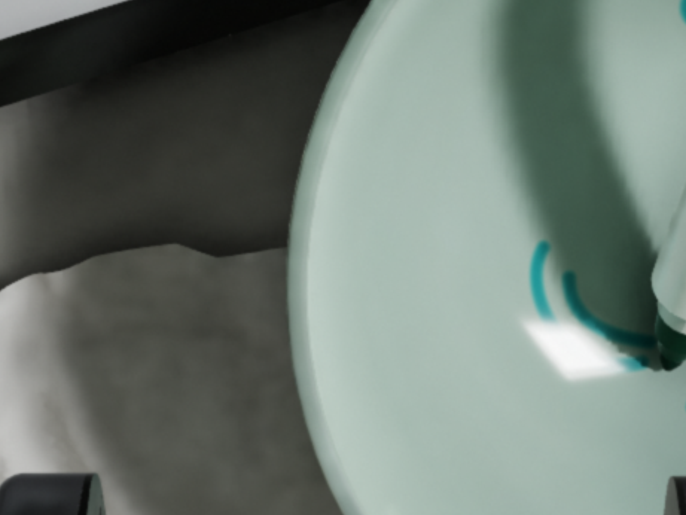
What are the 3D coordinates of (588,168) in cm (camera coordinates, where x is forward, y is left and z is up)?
(30.9, -4.7, 1.7)

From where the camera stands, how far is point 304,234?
0.23m

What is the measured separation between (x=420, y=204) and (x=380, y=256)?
0.53 inches

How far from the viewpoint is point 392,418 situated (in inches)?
11.23

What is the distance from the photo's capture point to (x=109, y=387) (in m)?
0.30

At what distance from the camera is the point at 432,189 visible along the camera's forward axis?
0.30m

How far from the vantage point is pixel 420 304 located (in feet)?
0.98

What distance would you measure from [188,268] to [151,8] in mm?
49

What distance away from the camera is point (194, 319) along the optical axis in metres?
0.30

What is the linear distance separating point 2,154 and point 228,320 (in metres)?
0.05

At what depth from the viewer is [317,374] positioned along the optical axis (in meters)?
0.24

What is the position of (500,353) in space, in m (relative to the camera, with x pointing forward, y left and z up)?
(0.308, -0.030, -0.018)

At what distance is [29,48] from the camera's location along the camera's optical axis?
0.917ft

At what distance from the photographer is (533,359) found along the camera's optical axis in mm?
310

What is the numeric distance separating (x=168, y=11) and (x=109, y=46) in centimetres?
1.2

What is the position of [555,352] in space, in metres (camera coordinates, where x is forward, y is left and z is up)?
(0.312, -0.041, -0.018)
